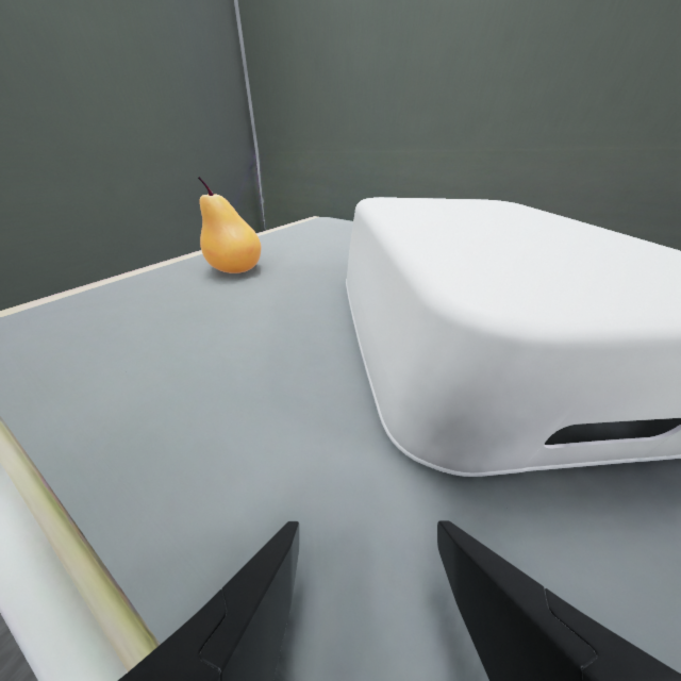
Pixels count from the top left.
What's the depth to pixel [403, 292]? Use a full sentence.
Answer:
From where the picture was taken, pixel [403, 292] is about 13.2 centimetres away.
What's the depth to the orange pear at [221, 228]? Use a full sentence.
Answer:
From where the picture was taken, the orange pear at [221, 228] is about 29.5 centimetres away.
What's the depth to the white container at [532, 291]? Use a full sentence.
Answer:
From where the picture was taken, the white container at [532, 291] is about 10.7 centimetres away.
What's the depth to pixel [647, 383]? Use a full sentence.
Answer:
From where the picture was taken, pixel [647, 383] is about 10.3 centimetres away.
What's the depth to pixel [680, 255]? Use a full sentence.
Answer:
From where the picture was taken, pixel [680, 255] is about 15.2 centimetres away.
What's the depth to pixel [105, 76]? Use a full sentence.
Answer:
From where the picture was taken, pixel [105, 76] is about 82.2 centimetres away.
